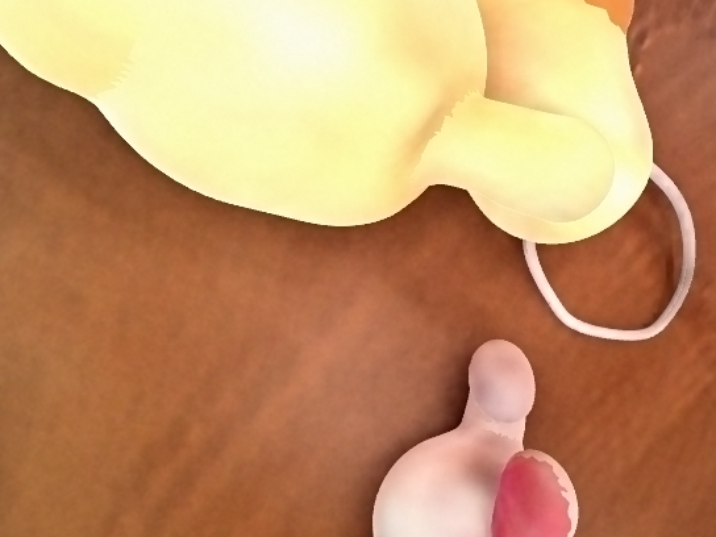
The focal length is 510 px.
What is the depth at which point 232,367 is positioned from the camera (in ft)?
0.27

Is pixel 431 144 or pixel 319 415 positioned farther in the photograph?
pixel 319 415

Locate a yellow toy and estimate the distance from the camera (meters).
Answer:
(374,26), 0.044 meters

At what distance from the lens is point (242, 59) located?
44 mm

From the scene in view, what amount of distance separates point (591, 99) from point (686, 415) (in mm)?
83

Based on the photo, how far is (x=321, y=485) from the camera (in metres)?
0.09

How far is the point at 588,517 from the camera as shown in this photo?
104 mm

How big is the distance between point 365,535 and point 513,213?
66 mm

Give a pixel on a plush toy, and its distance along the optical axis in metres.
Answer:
(486, 525), 0.066 metres

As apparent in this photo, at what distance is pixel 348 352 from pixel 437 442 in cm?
2.1

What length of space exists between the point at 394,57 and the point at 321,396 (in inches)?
2.26

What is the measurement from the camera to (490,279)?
0.09 m

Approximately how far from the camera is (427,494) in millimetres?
70

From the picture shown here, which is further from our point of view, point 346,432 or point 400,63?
point 346,432

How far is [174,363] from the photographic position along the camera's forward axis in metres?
0.08

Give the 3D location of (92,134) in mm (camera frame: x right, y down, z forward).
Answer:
(-34, -17, 72)

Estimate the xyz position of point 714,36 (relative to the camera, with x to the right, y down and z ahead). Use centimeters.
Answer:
(6.4, -4.1, 8.8)

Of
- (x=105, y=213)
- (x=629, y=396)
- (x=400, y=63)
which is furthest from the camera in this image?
(x=629, y=396)

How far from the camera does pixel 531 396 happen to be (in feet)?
0.25
